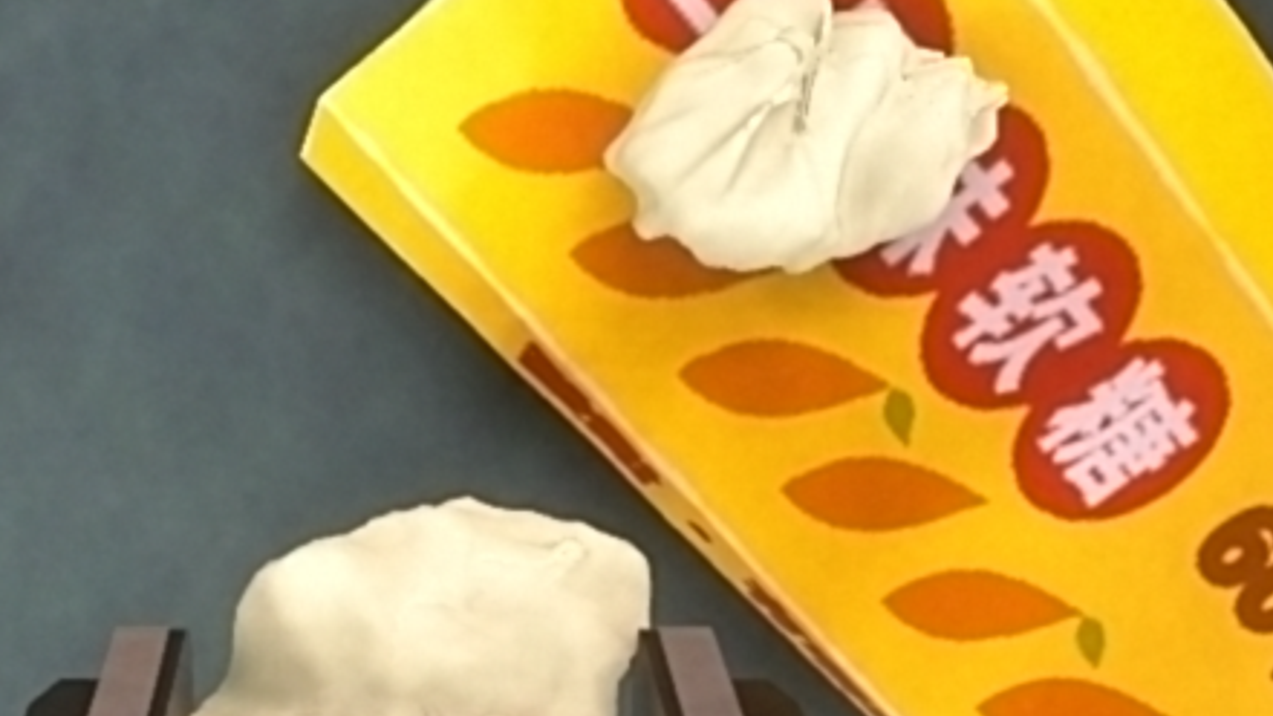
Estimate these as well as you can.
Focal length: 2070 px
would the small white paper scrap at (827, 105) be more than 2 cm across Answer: Yes.
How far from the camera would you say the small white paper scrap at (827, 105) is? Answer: Approximately 21.0 cm.
